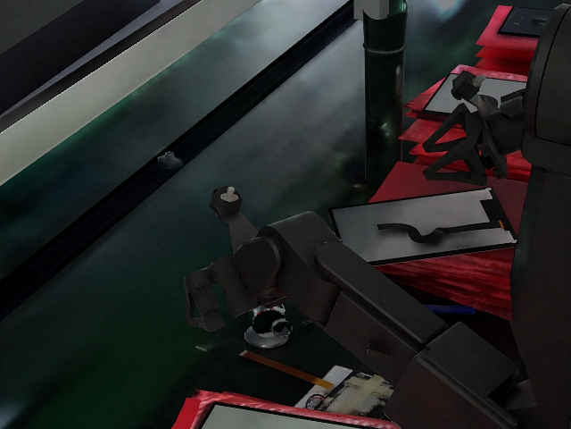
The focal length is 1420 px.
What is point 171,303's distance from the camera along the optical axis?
1.853 m

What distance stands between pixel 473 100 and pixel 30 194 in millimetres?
733

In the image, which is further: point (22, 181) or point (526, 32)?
point (526, 32)

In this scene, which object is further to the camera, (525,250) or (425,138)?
(425,138)

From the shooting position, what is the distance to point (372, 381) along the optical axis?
1664 mm

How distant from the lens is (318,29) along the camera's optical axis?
2782 mm

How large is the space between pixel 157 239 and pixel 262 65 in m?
0.676

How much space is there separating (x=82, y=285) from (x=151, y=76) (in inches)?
20.32

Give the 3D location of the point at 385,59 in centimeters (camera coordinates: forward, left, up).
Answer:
(204.2, -14.5, 22.3)

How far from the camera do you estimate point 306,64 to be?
2.593m

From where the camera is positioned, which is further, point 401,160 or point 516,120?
point 401,160

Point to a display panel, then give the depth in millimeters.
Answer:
(399,223), 1858 millimeters

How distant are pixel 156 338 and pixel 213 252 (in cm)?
22.8

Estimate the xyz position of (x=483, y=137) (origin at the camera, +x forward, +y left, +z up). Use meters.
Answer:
(1.775, -0.248, 0.097)

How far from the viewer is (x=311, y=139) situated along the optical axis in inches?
90.54

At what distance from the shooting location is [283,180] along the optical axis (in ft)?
7.122

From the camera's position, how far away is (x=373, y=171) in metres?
2.133

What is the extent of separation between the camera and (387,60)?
6.702 ft
